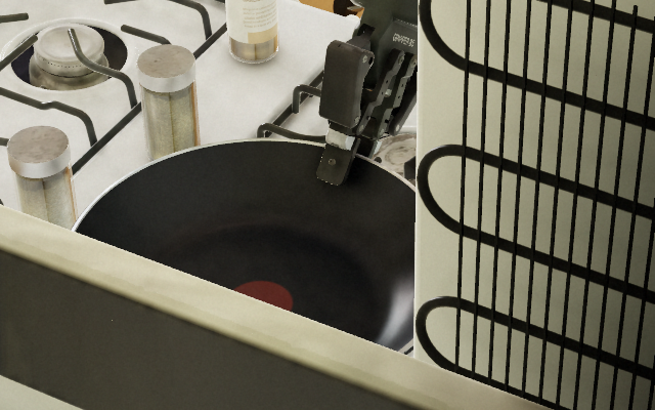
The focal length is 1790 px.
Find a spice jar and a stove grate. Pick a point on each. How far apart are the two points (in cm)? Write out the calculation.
Spice jar: pixel (250, 19), depth ≈ 148.2 cm
Stove grate: pixel (125, 121), depth ≈ 145.3 cm
Difference across the image ≈ 13.1 cm
Depth difference = 148.2 - 145.3 = 2.9 cm
Total distance = sqrt(difference across the image^2 + depth difference^2) = sqrt(13.1^2 + 2.9^2) = 13.4 cm
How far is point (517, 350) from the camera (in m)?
0.874
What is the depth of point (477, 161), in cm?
79.3
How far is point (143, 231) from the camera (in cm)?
128.4
